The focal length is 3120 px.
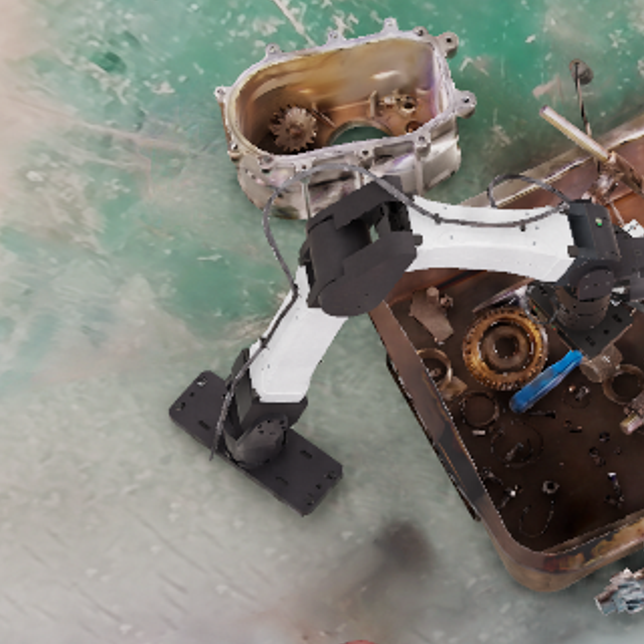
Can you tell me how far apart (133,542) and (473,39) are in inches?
28.92

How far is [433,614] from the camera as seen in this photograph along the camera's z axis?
3294 millimetres

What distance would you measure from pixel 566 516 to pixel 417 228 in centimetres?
46.7

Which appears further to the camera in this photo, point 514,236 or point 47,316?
point 47,316

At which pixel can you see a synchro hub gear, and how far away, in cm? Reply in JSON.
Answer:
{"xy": [532, 343], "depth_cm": 338.6}

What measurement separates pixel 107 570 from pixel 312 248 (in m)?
0.489

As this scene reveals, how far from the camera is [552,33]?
11.910 feet

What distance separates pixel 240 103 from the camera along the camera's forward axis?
3.487 metres

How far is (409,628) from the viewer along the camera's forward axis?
10.789 feet

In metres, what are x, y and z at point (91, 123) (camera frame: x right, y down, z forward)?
(-0.267, -0.229, 3.613)

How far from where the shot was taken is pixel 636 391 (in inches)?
133.77

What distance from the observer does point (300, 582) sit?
10.901 ft

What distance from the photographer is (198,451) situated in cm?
340.5

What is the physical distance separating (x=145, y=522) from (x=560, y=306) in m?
0.514

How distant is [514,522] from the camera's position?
3.334 metres

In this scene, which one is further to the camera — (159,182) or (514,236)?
(159,182)

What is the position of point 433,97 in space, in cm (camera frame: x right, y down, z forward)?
(12.8, -25.7, 356.6)
